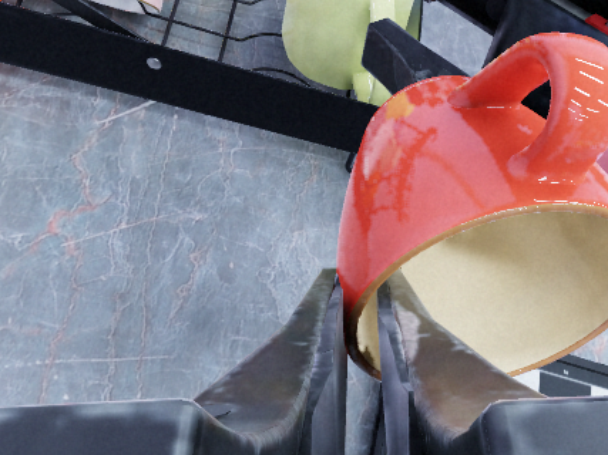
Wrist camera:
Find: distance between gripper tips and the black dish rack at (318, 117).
0.285 metres
